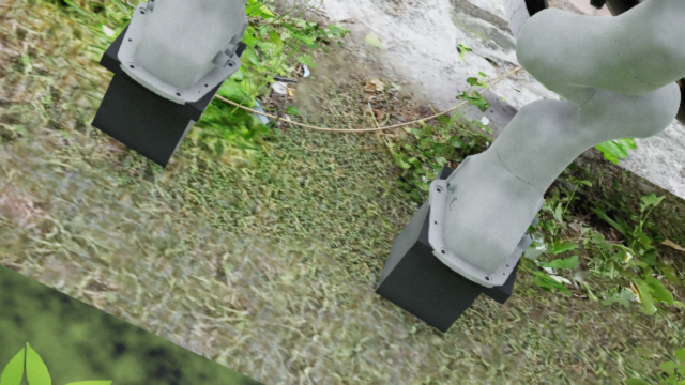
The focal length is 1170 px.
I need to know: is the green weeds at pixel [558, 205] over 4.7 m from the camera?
no
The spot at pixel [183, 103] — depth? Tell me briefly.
About 1.76 m from the camera.
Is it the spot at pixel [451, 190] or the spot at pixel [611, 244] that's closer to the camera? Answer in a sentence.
Pretty sure it's the spot at pixel [451, 190].
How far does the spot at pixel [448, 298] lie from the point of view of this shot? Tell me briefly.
Close to 1.95 m.
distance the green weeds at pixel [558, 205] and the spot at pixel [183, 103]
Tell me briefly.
About 0.90 m apart.
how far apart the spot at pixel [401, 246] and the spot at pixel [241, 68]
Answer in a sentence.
It's about 0.43 m.
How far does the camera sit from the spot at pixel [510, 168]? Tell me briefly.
Maybe 1.78 m.
